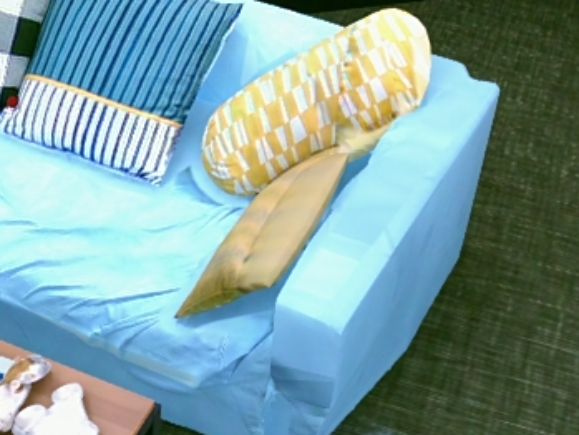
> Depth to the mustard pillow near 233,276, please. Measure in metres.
About 2.30 m.
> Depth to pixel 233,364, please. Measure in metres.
About 2.38 m.
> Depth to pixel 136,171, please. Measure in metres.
About 2.72 m.
